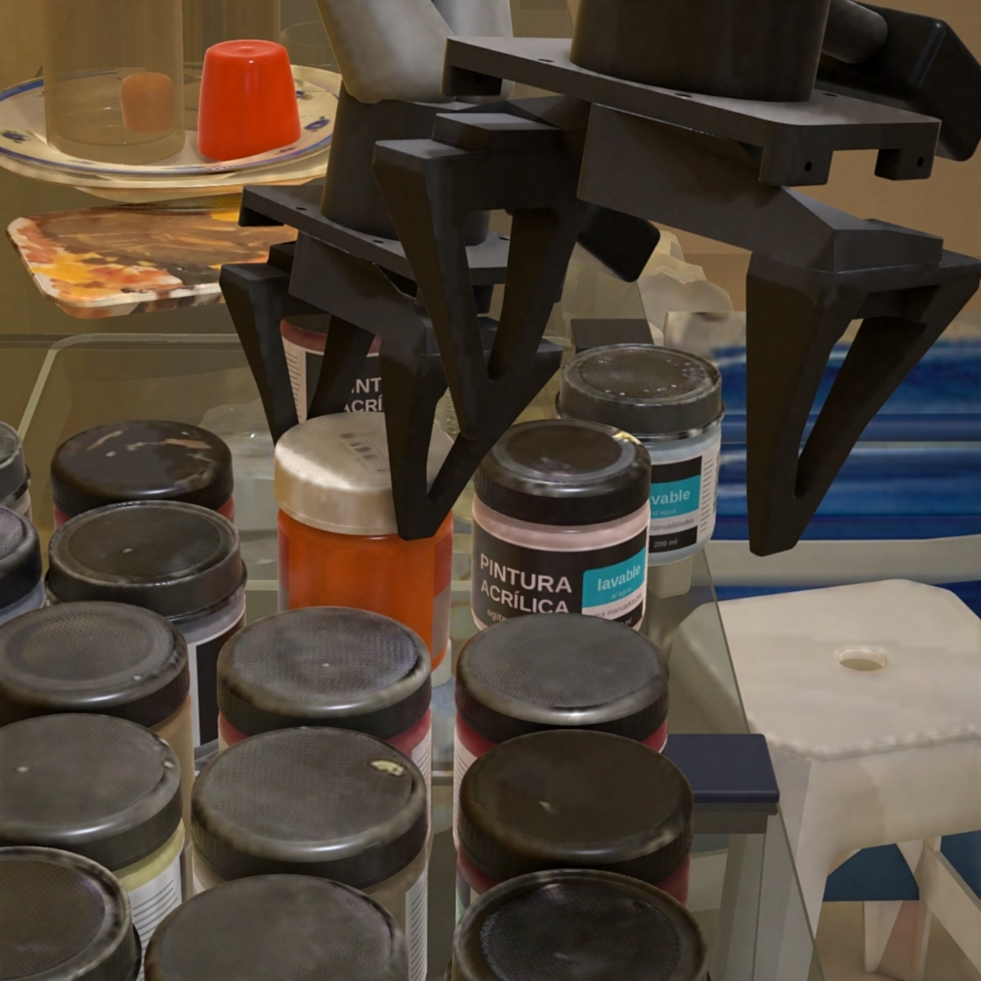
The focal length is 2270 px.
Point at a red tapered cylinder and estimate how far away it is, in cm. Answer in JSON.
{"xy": [245, 126], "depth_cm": 136.2}
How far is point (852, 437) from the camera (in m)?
0.524
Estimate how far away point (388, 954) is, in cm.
58.6
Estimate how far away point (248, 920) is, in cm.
59.8
